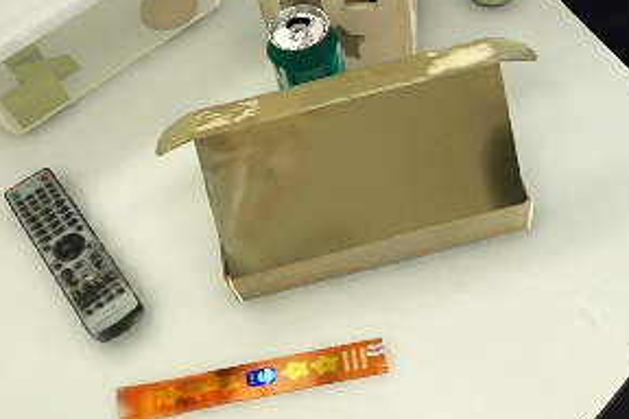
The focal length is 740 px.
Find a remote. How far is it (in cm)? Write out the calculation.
Position in the image: (66, 232)
Endpoints: (50, 271), (100, 238)
Span in the image = sqrt((100 - 50)**2 + (271 - 238)**2) = 60 px
Physical span ~ 5.1 cm
Distance = focal length * physical span / span in the image = 740 * 5.1 / 60 = 62.9 cm
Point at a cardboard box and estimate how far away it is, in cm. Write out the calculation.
Position in the image: (337, 184)
Endpoints: (338, 74), (386, 265)
Span in the image = sqrt((386 - 338)**2 + (265 - 74)**2) = 197 px
Physical span ~ 16.6 cm
Distance = focal length * physical span / span in the image = 740 * 16.6 / 197 = 62.4 cm
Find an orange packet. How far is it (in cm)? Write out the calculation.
Position in the image: (263, 382)
Endpoints: (117, 407), (383, 356)
Span in the image = sqrt((383 - 117)**2 + (407 - 356)**2) = 271 px
Physical span ~ 21.9 cm
Distance = focal length * physical span / span in the image = 740 * 21.9 / 271 = 59.8 cm
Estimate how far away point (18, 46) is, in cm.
68.3
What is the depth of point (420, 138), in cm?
59.3
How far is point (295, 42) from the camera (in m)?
0.638
